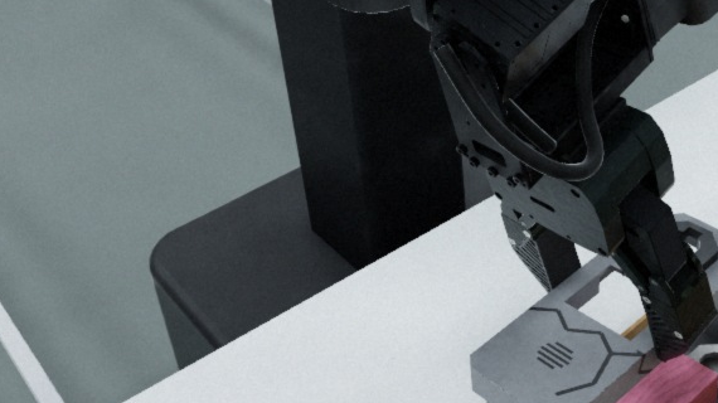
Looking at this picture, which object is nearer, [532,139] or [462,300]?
[532,139]

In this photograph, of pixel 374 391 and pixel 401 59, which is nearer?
pixel 374 391

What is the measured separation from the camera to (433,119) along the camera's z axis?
1322 mm

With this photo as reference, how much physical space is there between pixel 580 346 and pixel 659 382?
6.9 centimetres

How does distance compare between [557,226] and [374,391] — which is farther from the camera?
[374,391]

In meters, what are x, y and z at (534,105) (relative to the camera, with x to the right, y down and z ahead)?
(0.086, -0.048, 0.539)

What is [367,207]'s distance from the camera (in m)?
1.341

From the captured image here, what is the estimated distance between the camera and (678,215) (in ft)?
2.341

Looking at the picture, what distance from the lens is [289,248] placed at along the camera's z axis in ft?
4.940

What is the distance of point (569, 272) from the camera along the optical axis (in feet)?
2.234

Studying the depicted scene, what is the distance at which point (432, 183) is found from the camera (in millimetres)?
1375

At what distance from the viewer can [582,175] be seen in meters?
0.477

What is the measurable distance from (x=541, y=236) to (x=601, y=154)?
155 mm

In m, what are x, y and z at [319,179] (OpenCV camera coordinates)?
(-0.052, -0.029, 1.428)

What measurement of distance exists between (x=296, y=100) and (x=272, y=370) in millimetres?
657

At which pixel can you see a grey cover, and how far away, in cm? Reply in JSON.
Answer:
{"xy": [520, 365], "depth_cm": 62.9}

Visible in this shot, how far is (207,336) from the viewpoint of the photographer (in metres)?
1.402

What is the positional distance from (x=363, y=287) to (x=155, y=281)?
74.4 centimetres
